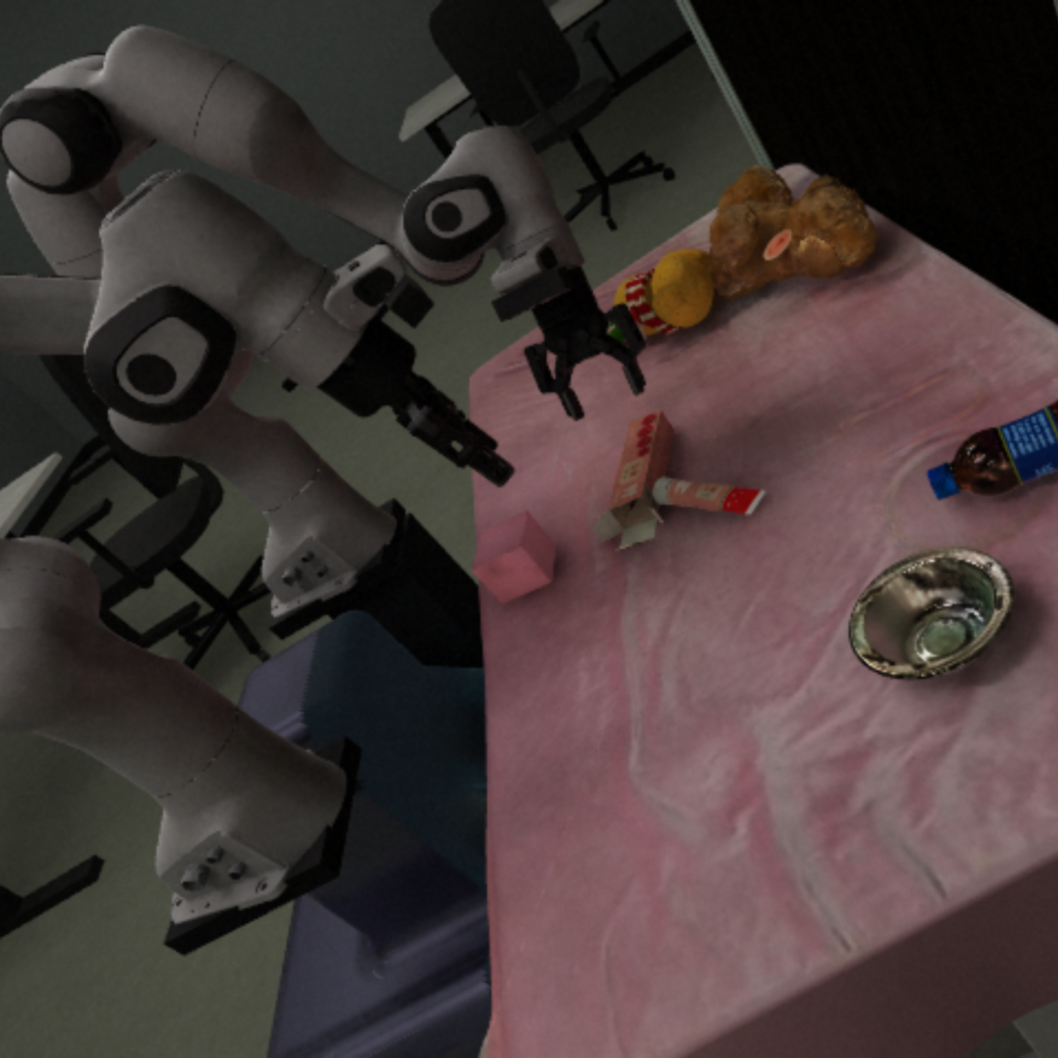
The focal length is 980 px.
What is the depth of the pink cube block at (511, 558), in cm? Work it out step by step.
Physical size ≈ 10.2 cm
Edges: (476, 576), (550, 539)
Apparent size = sqrt((550 - 476)^2 + (576 - 539)^2) = 83 px
Depth = focal length * physical size / apparent size = 980 * 10.2 / 83 = 120.4 cm
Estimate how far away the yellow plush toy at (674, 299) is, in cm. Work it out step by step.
Physical size ≈ 10.0 cm
Edges: (654, 267), (691, 326)
Apparent size = sqrt((691 - 654)^2 + (326 - 267)^2) = 70 px
Depth = focal length * physical size / apparent size = 980 * 10.0 / 70 = 140.0 cm
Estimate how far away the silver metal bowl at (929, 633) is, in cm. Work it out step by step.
Physical size ≈ 13.0 cm
Edges: (850, 612), (1011, 612)
Apparent size = 1011 - 850 = 161 px
Depth = focal length * physical size / apparent size = 980 * 13.0 / 161 = 79.1 cm
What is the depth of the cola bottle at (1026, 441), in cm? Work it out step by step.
Physical size ≈ 5.4 cm
Edges: (1017, 418), (1040, 478)
Apparent size = sqrt((1040 - 1017)^2 + (478 - 418)^2) = 64 px
Depth = focal length * physical size / apparent size = 980 * 5.4 / 64 = 82.7 cm
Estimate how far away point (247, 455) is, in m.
1.285
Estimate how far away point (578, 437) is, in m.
1.383
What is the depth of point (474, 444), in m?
0.799
